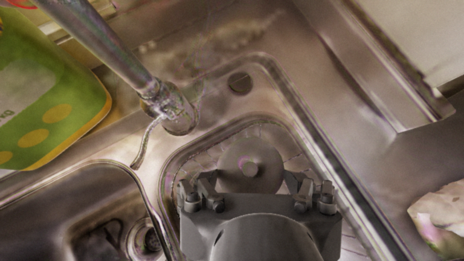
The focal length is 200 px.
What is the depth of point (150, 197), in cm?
26.2
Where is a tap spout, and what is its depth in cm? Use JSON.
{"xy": [159, 99], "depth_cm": 19.2}
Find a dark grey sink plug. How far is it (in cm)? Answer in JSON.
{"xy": [261, 160], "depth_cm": 22.4}
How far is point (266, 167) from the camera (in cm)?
22.2
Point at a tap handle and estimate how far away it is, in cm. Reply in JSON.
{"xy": [142, 151], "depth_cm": 20.4}
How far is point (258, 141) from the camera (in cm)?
23.0
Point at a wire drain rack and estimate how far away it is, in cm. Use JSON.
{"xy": [237, 132], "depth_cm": 28.2}
